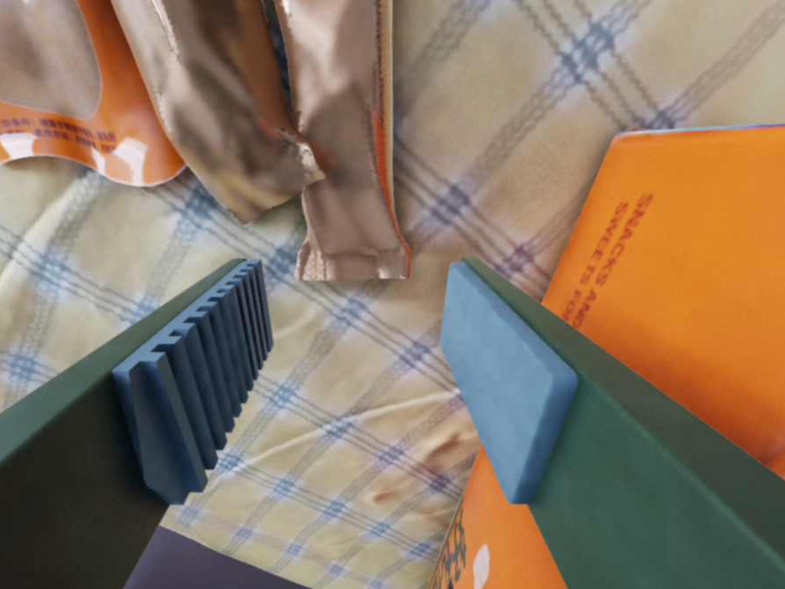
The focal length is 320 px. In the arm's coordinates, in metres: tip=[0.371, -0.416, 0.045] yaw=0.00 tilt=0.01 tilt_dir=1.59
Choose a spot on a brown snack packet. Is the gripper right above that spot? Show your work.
Brown snack packet: pixel (346, 61)
Where the gripper would land: (355, 271)
Offset right in the image: about 0.000 m
Offset up in the image: about 0.051 m
Image right, in the arm's axes = (cos(yaw), sin(yaw)) = (cos(0.00), sin(0.00)) = (1.000, 0.000)
Image up, in the arm's axes = (-sin(yaw), cos(yaw)) = (0.000, 1.000)
Move = offset right * image right + offset up * image up = 0.000 * (1.000, 0.000) + 0.051 * (0.000, 1.000) = (0.000, 0.051) m
New position = tip + move = (0.371, -0.416) + (0.000, 0.051) = (0.371, -0.365) m
Distance to move = sqrt(0.000^2 + 0.051^2) = 0.051 m
Lined up (within 0.02 m)? 0.051 >= 0.02, so no
